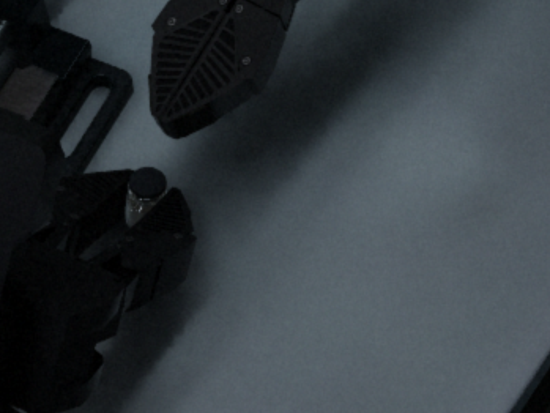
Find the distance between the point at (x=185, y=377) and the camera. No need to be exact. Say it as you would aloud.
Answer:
one hundred twenty-seven centimetres
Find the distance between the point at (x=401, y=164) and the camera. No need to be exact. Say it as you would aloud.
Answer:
one hundred thirty-five centimetres
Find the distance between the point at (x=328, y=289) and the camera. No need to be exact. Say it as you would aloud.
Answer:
one hundred thirty centimetres
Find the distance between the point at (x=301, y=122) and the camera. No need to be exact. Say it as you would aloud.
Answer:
one hundred thirty-seven centimetres
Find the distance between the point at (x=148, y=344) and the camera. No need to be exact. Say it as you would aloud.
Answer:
one hundred twenty-eight centimetres
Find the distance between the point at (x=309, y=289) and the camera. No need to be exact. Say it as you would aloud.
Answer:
one hundred thirty centimetres
